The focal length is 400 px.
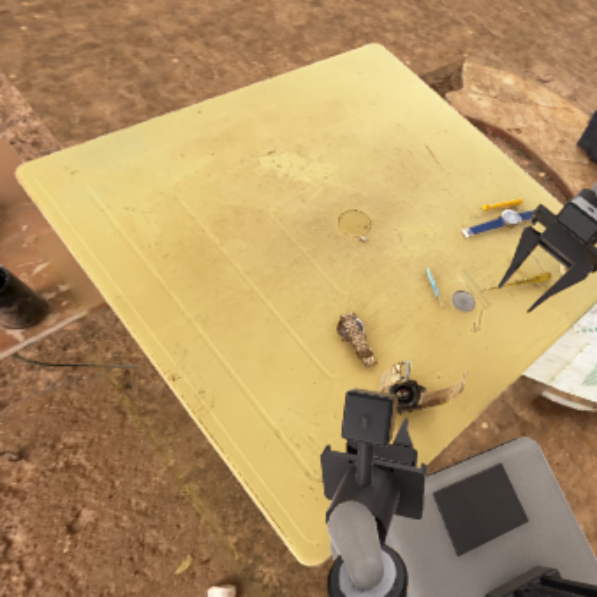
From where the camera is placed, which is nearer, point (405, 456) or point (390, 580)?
point (390, 580)

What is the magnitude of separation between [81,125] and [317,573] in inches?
68.02

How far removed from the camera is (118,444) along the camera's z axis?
3.852 ft

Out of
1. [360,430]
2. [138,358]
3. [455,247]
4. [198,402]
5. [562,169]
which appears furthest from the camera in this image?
[562,169]

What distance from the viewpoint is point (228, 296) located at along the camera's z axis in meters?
0.581

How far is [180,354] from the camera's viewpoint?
541mm

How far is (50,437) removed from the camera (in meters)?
1.202

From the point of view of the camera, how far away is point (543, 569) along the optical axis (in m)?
0.695

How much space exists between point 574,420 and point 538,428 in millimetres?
137

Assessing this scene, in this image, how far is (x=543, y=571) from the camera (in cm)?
68.6

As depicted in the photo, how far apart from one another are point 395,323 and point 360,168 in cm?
29.3

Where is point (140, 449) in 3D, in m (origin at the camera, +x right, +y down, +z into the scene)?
(-0.391, 0.414, 1.161)

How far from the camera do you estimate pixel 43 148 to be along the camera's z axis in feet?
5.723

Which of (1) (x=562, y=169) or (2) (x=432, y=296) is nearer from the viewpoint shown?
(2) (x=432, y=296)

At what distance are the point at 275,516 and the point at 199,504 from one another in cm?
73.9

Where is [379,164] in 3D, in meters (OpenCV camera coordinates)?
(0.150, -0.222, 0.700)

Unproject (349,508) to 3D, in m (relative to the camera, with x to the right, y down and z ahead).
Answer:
(0.043, 0.172, 0.305)

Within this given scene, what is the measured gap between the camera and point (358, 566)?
0.817 feet

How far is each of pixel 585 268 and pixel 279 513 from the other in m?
0.437

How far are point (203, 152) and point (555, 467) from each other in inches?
47.29

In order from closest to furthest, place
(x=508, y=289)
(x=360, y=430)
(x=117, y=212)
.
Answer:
1. (x=360, y=430)
2. (x=508, y=289)
3. (x=117, y=212)

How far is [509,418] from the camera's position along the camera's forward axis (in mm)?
1098
